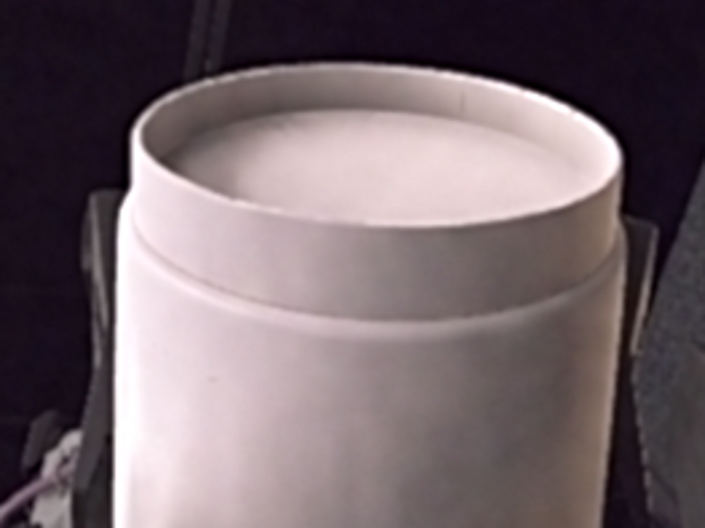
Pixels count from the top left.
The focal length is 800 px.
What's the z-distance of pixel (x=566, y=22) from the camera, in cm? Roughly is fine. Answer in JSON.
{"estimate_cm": 156}
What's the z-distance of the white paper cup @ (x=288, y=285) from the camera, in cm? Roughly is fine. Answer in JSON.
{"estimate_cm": 8}
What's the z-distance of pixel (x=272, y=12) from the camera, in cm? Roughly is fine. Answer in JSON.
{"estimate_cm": 143}
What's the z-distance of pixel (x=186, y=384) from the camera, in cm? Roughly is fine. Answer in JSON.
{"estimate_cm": 9}
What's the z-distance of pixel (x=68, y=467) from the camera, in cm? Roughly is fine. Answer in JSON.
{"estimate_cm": 41}
